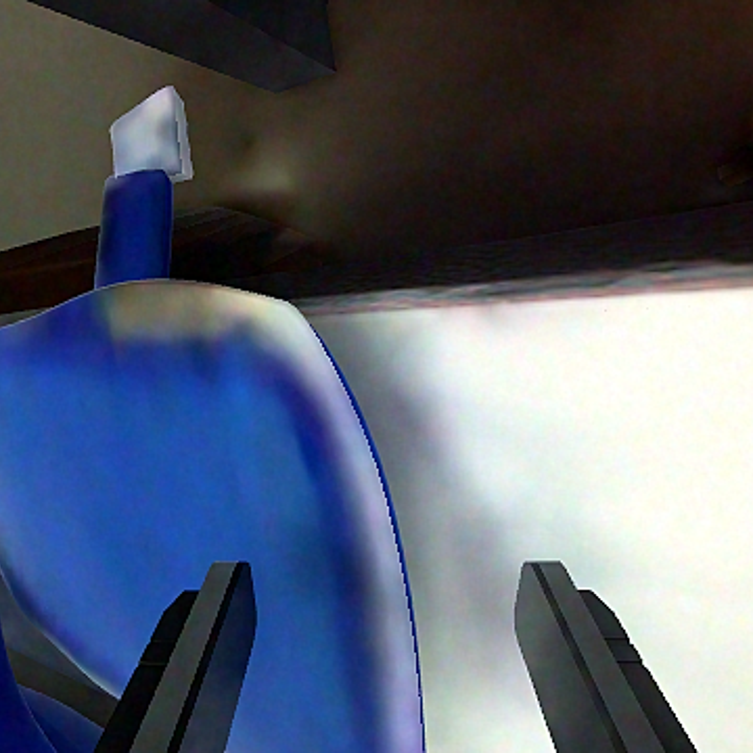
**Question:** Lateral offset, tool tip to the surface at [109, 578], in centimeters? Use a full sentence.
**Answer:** Lining my fingers up with the surface at [109, 578] takes a sideways move of 8.9 cm left.

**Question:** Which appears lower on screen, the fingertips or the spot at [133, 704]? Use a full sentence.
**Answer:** The spot at [133, 704] is lower in the picture.

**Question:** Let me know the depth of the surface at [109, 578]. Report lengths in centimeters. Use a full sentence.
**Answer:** The camera's distance to the surface at [109, 578] comes out to 14.4 cm.

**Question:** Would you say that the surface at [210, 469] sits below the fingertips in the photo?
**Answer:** No.

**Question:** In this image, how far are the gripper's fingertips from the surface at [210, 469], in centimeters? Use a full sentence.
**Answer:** Distance from the claw tips to the surface at [210, 469] is estimated at 5.5 cm.

